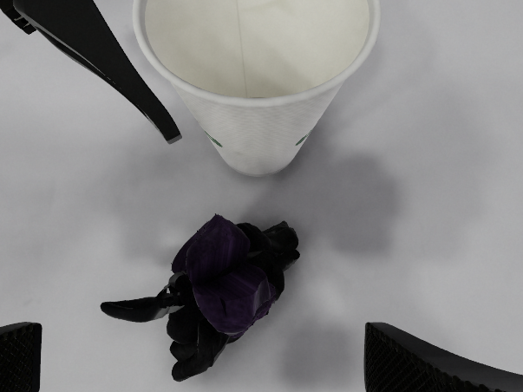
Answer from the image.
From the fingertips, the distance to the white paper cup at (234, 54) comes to 0.147 metres.
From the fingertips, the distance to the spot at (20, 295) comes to 0.145 metres.
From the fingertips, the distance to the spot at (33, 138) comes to 0.195 metres.
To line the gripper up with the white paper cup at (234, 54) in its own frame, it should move 0.003 metres right and 0.127 metres up.
